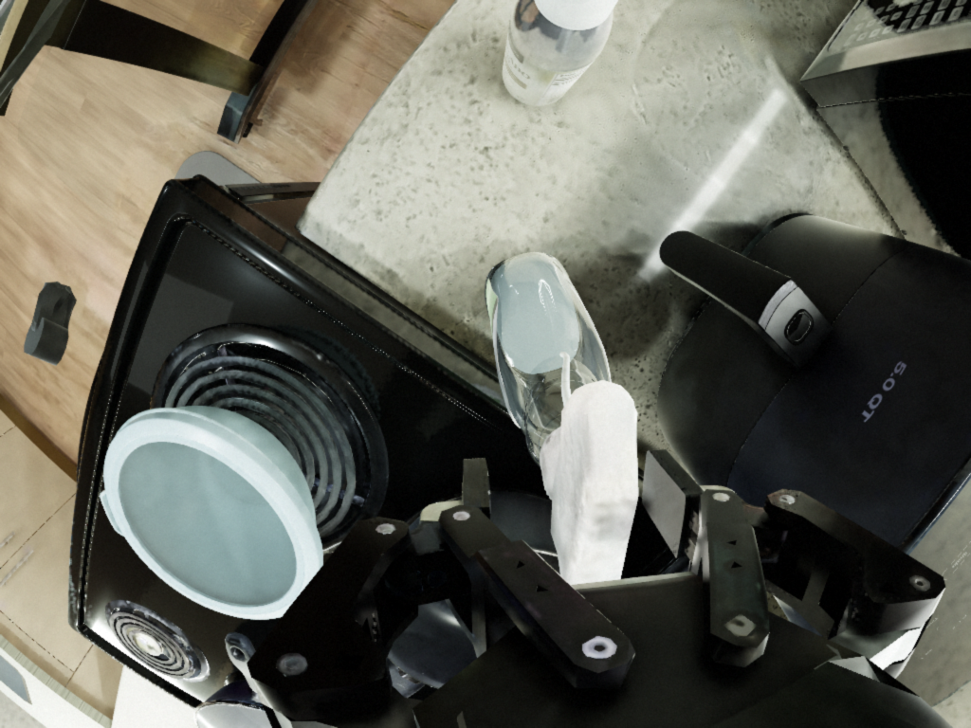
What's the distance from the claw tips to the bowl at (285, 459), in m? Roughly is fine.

That's about 0.22 m.

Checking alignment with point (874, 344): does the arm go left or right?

I'm going with right.

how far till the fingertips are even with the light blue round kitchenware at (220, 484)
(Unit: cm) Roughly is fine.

Approximately 10 cm.

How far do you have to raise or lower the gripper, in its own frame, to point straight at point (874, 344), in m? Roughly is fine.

Shift 0.04 m up.

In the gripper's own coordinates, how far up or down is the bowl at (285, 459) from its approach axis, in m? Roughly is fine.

Go 0.05 m down.

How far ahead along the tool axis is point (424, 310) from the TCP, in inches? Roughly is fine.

Something like 10 in.

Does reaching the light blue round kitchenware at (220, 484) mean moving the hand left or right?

Pretty sure it's left.

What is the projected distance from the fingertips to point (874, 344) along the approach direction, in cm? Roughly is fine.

Approximately 4 cm.

